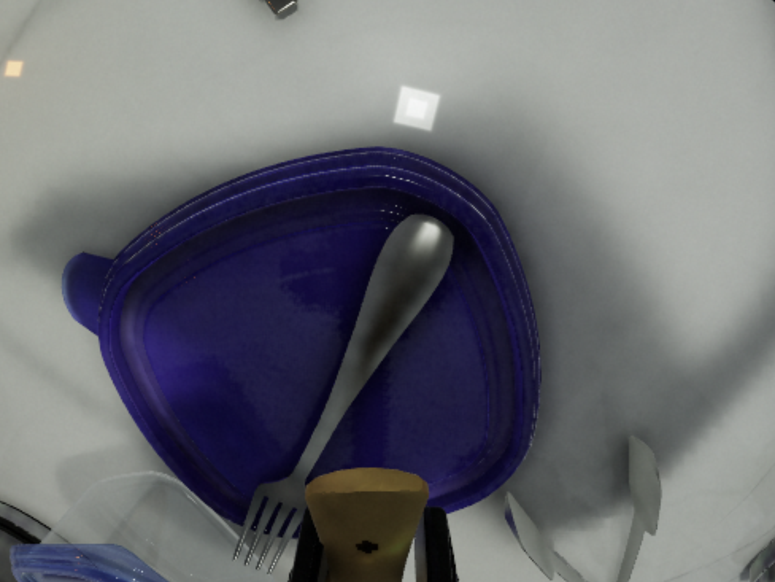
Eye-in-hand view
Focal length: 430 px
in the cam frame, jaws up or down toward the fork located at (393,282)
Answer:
up
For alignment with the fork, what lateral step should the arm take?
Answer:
right by 0.8 cm
